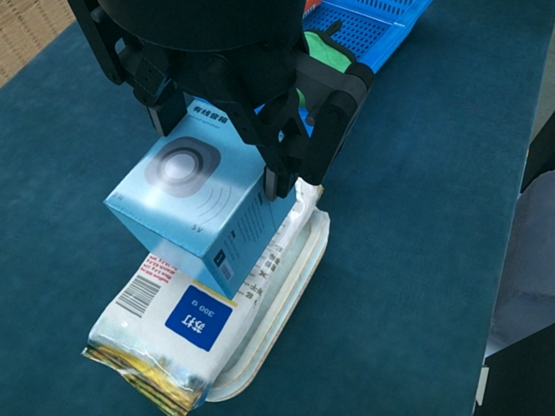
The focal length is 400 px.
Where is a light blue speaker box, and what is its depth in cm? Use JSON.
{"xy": [166, 199], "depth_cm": 21.6}
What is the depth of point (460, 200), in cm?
44.0
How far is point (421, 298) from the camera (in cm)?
38.8
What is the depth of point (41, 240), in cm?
45.3
